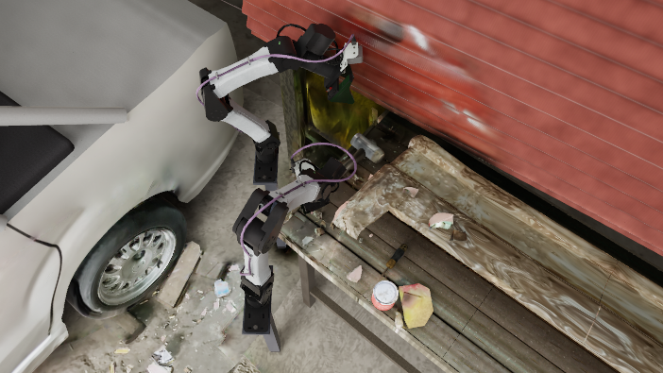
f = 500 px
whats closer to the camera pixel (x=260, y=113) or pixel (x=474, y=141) pixel (x=474, y=141)
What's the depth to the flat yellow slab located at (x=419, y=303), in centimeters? 149 cm
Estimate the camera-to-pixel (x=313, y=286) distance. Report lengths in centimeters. 194 cm
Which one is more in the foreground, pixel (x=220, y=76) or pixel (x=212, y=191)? pixel (x=220, y=76)
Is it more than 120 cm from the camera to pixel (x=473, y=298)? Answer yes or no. yes
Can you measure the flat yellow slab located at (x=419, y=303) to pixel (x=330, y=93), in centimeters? 66 cm
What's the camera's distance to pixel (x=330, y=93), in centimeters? 143 cm
